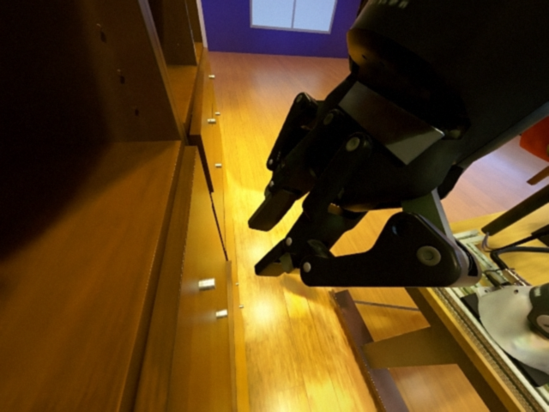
Out of point (x=3, y=408) and point (x=54, y=317), the one further from the camera is point (x=54, y=317).
The depth of point (x=23, y=238) is 13.9 centimetres.
The scene depth at the drawer near (x=179, y=319) is 12.8 centimetres.
Given point (x=195, y=186) and point (x=183, y=50), the farther one from the lens is point (x=183, y=50).
